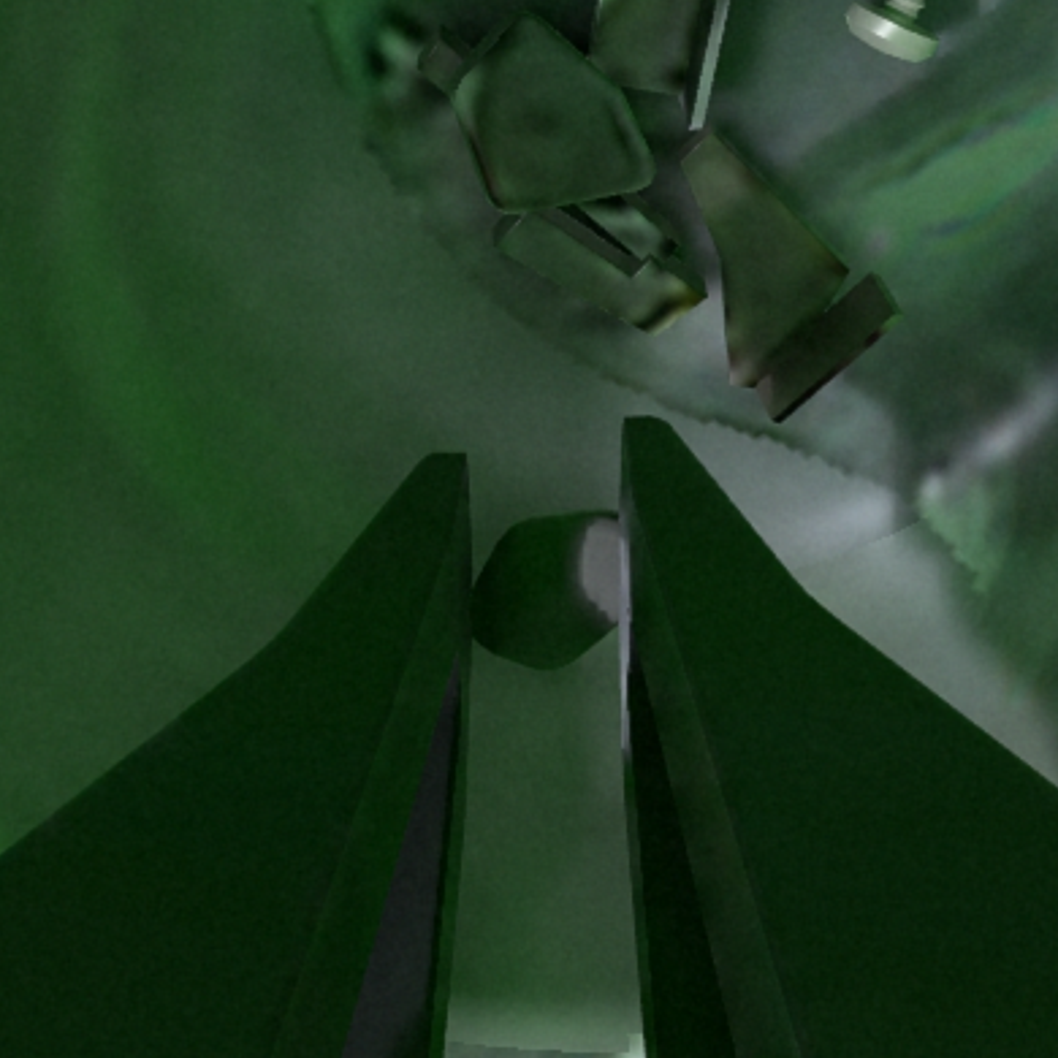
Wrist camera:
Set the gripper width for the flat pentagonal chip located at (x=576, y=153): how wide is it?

14 mm.

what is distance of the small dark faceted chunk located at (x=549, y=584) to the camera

118 mm.

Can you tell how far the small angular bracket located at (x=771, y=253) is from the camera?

145 mm.

